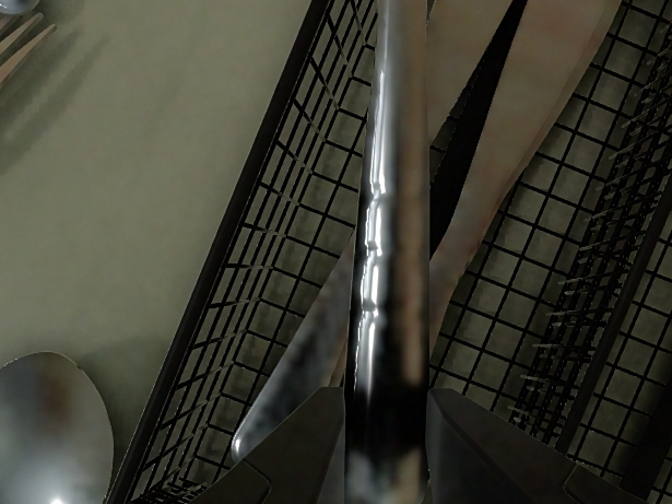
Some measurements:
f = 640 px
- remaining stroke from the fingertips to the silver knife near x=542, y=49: 91 millimetres
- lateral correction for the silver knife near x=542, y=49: right
